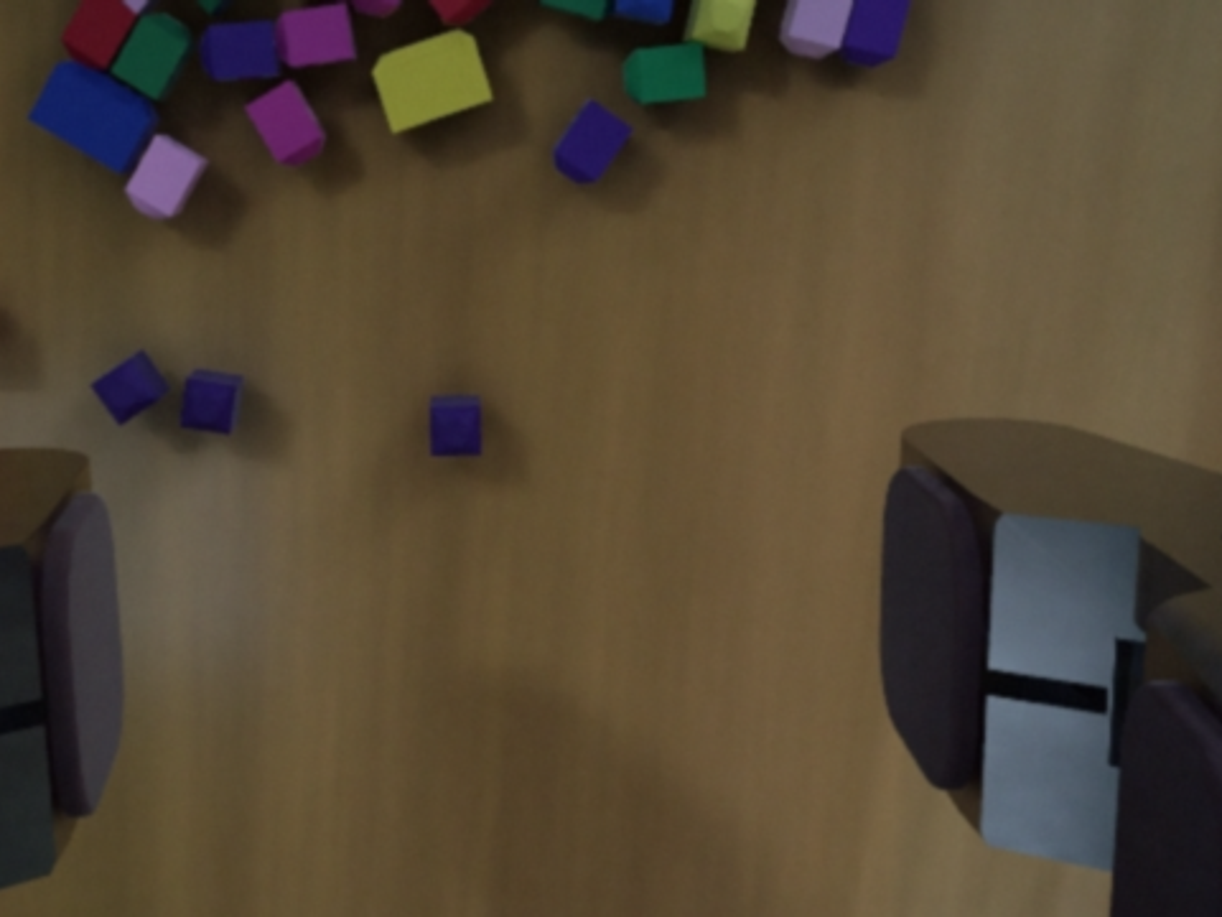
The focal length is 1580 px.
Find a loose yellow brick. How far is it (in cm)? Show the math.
Location: (421, 67)
Opposite edges: (379, 96), (481, 62)
Span in the image = sqrt((481 - 379)**2 + (96 - 62)**2) = 108 px
Physical span ~ 1.6 cm
Distance = focal length * physical span / span in the image = 1580 * 1.6 / 108 = 23.4 cm
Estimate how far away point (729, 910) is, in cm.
27.8
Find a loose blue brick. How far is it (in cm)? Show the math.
Location: (80, 95)
Opposite edges: (46, 83), (145, 143)
Span in the image = sqrt((145 - 46)**2 + (143 - 83)**2) = 116 px
Physical span ~ 1.7 cm
Distance = focal length * physical span / span in the image = 1580 * 1.7 / 116 = 23.2 cm
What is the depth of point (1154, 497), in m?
0.148
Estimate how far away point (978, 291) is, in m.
0.254
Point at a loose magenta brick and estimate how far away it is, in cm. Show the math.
Location: (322, 29)
Opposite edges: (275, 42), (351, 31)
Span in the image = sqrt((351 - 275)**2 + (42 - 31)**2) = 77 px
Physical span ~ 1.2 cm
Distance = focal length * physical span / span in the image = 1580 * 1.2 / 77 = 24.6 cm
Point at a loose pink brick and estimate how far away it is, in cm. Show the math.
Location: (156, 174)
Opposite edges: (145, 213), (183, 147)
Span in the image = sqrt((183 - 145)**2 + (213 - 147)**2) = 76 px
Physical span ~ 1.2 cm
Distance = focal length * physical span / span in the image = 1580 * 1.2 / 76 = 24.9 cm
